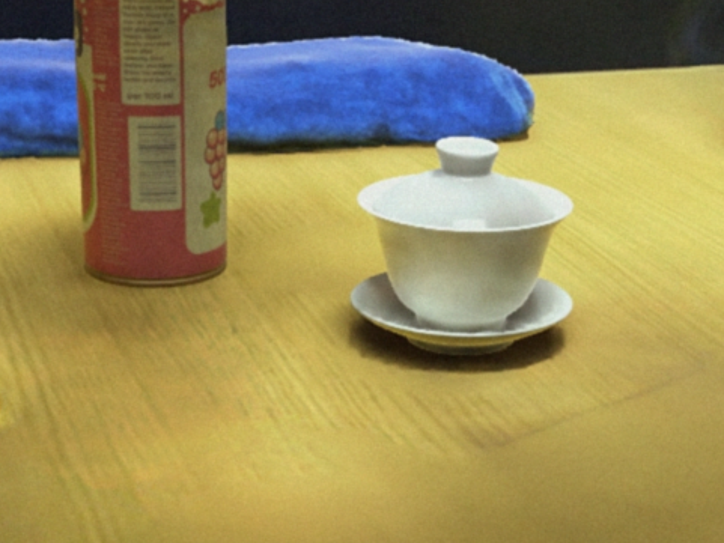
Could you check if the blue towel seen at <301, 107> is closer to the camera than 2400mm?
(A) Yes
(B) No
A
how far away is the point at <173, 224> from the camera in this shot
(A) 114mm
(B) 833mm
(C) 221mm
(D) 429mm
B
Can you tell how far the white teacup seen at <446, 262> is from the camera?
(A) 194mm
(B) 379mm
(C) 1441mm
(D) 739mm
D
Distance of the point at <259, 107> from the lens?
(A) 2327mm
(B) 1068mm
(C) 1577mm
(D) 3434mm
B
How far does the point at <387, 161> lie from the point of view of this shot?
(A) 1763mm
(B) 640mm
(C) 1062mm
C
